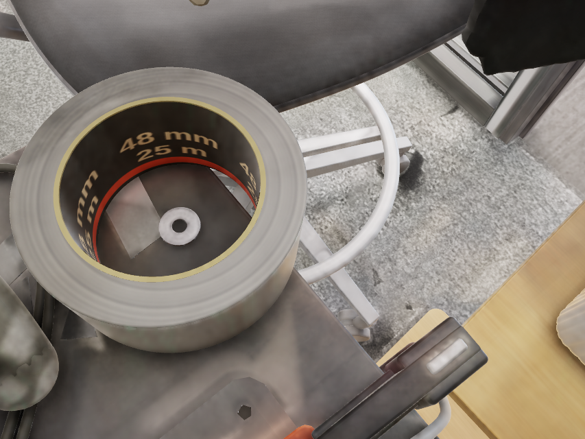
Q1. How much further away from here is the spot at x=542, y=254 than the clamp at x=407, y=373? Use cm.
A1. Roughly 23.6 centimetres.

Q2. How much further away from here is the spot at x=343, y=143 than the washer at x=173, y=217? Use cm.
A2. Roughly 71.4 centimetres.

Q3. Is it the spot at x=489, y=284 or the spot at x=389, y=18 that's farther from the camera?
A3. Farther: the spot at x=489, y=284

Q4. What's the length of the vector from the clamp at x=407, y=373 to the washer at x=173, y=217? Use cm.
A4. About 12.8 centimetres.

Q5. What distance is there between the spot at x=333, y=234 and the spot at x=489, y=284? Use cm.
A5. Somewhere around 34.3 centimetres.

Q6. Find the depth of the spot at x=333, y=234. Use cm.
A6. It's about 115.9 centimetres away.

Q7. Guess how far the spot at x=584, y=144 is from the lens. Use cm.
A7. Estimated at 127.8 centimetres.

